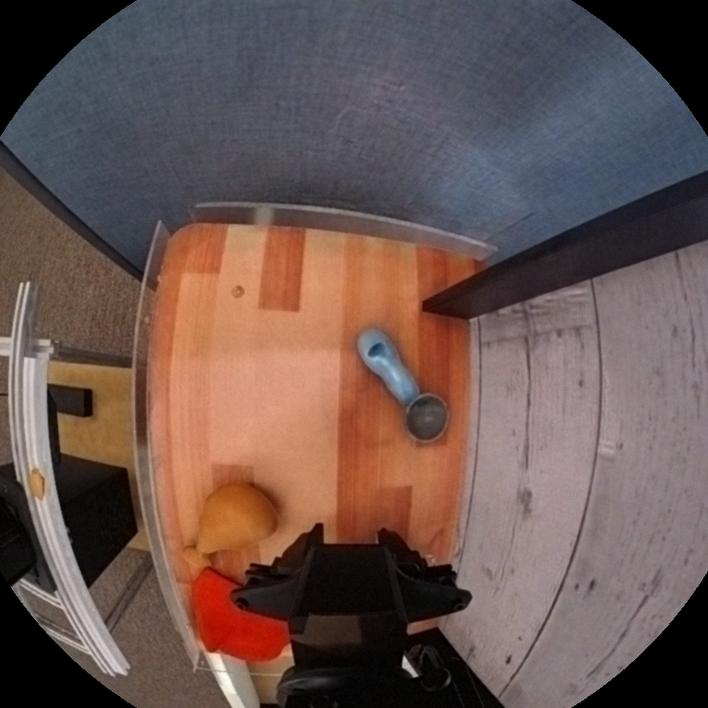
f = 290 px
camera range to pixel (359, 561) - 73 mm
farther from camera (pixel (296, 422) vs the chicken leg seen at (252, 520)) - pixel (296, 422)
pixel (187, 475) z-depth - 166 mm
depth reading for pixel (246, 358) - 184 mm
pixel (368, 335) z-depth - 191 mm
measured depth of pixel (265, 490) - 179 mm
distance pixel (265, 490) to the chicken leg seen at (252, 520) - 34 mm
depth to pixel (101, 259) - 591 mm
